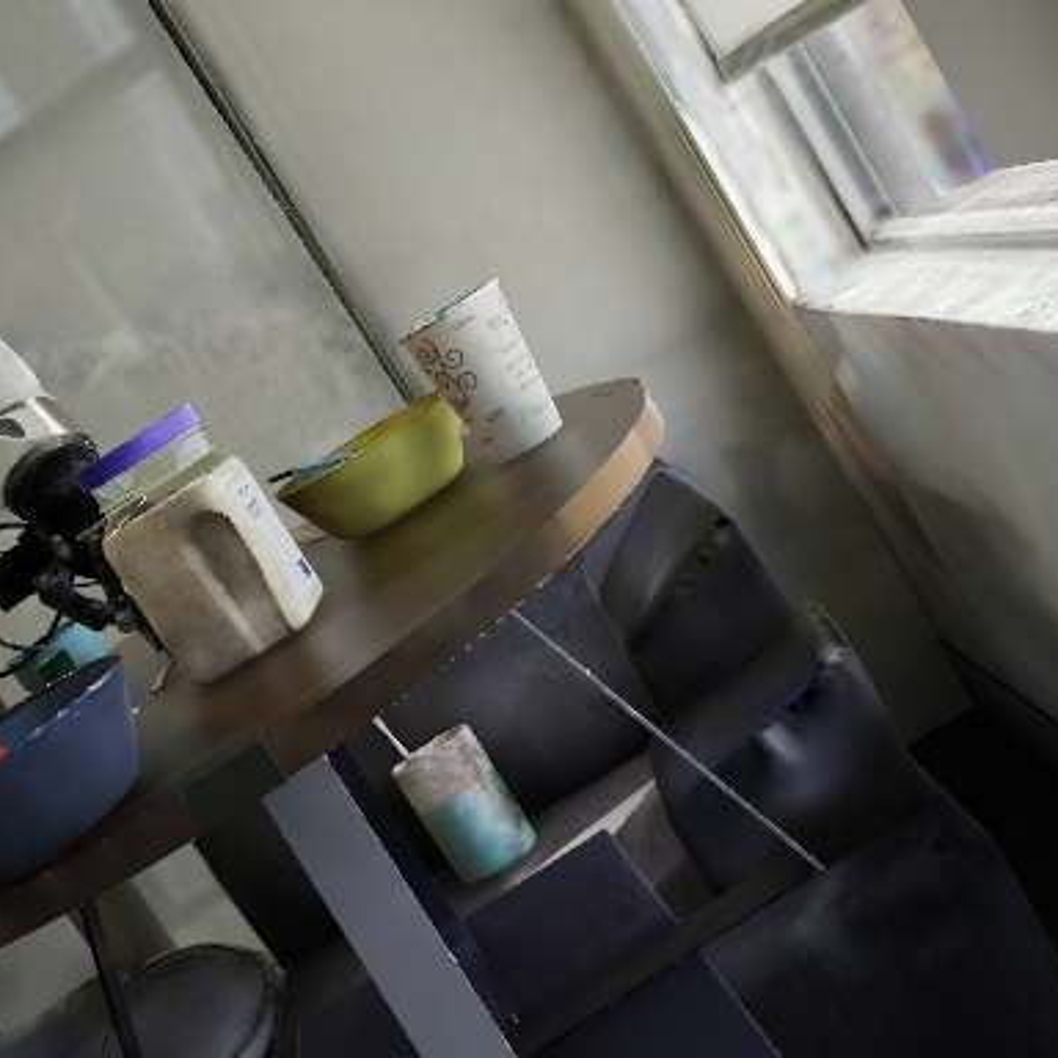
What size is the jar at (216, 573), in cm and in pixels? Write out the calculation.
Physical size ≈ 15.1 cm
Endpoints: (143, 460), (265, 649)
Apparent size = √((265 − 143)² + (649 − 460)²) = 225 px
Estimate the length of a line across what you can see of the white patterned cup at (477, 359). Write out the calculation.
Physical size ≈ 12.4 cm
Endpoints: (446, 309), (531, 445)
Apparent size = √((531 − 446)² + (445 − 309)²) = 160 px
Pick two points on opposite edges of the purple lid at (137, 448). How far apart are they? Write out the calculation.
Physical size ≈ 9.0 cm
Endpoints: (80, 485), (193, 413)
Apparent size = √((193 − 80)² + (485 − 413)²) = 134 px
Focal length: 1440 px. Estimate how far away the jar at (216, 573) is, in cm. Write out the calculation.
Distance = focal length × physical size ÷ apparent size = 1440 × 15.1 ÷ 225 = 96.6 cm
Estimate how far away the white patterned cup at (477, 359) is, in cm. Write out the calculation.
Distance = focal length × physical size ÷ apparent size = 1440 × 12.4 ÷ 160 = 111.6 cm
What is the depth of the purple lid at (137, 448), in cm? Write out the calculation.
Distance = focal length × physical size ÷ apparent size = 1440 × 9.0 ÷ 134 = 96.7 cm
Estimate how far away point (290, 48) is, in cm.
250.3
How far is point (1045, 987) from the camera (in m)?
1.55
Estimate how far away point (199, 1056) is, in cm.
215.9
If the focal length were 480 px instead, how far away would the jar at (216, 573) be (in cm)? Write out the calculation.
Distance = focal length × physical size ÷ apparent size = 480 × 15.1 ÷ 225 = 32.2 cm
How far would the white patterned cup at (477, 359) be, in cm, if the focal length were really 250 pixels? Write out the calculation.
Distance = focal length × physical size ÷ apparent size = 250 × 12.4 ÷ 160 = 19.4 cm
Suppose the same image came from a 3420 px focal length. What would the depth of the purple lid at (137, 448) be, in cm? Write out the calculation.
Distance = focal length × physical size ÷ apparent size = 3420 × 9.0 ÷ 134 = 229.7 cm
